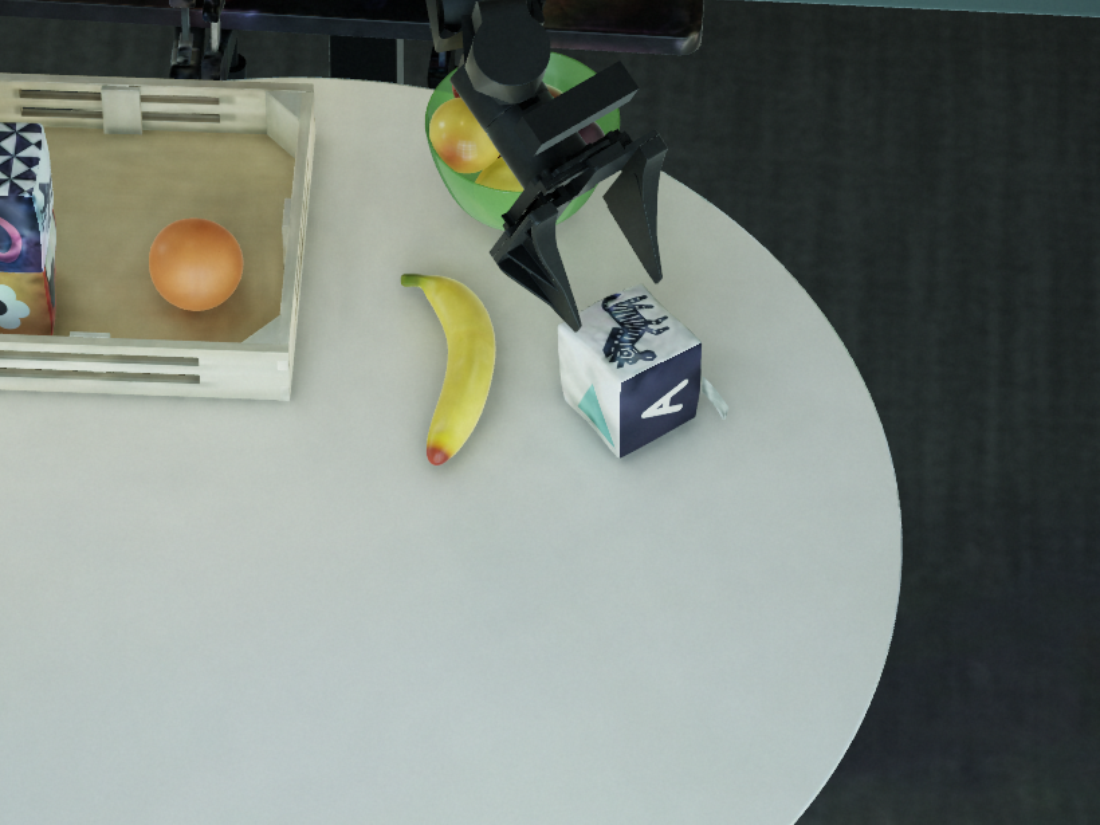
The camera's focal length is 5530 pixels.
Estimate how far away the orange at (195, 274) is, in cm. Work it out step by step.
True span ≈ 7.1 cm
Endpoints: (195, 217), (195, 311)
Span in pixels = 311 - 217 = 94 px
Distance = focal length * true span / span in pixels = 5530 * 7.1 / 94 = 417.7 cm
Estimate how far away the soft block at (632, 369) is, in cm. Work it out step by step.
True span ≈ 11.3 cm
Endpoints: (603, 298), (660, 437)
Span in pixels = sqrt((660 - 603)^2 + (437 - 298)^2) = 150 px
Distance = focal length * true span / span in pixels = 5530 * 11.3 / 150 = 416.6 cm
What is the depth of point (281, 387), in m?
4.179
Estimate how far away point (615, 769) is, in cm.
395.8
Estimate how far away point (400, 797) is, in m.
3.943
